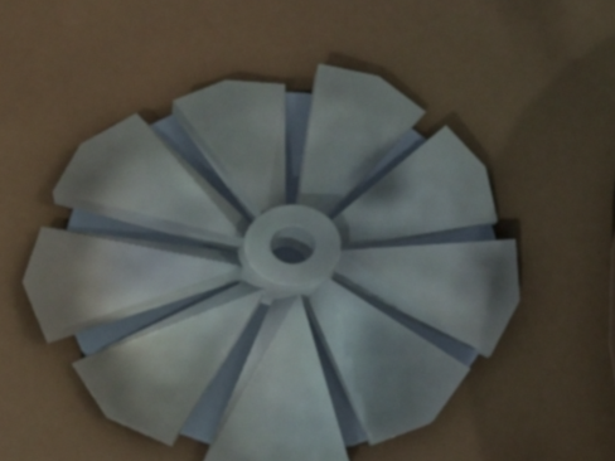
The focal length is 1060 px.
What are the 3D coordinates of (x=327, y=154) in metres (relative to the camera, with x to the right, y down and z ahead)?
(0.005, -0.018, 0.252)

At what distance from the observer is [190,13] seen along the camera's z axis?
0.273m

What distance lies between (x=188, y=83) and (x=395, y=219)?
63mm

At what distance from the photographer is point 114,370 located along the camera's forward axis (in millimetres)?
230

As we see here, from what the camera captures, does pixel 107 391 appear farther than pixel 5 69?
No

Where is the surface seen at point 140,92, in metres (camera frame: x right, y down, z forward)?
(-0.042, -0.034, 0.263)

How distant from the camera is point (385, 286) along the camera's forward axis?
24.3cm

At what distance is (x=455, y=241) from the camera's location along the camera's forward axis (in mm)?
257

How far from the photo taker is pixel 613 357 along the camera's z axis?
0.229 m

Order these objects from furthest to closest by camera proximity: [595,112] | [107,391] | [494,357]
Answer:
[595,112]
[494,357]
[107,391]

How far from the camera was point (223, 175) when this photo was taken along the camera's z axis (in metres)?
0.251

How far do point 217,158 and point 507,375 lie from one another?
8.4 cm

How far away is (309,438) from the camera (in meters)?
0.229

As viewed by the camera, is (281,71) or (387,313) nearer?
(387,313)

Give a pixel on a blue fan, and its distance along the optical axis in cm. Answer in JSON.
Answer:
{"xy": [353, 310], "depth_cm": 23.9}

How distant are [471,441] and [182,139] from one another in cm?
9.8

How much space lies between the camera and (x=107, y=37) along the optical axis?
26.7cm
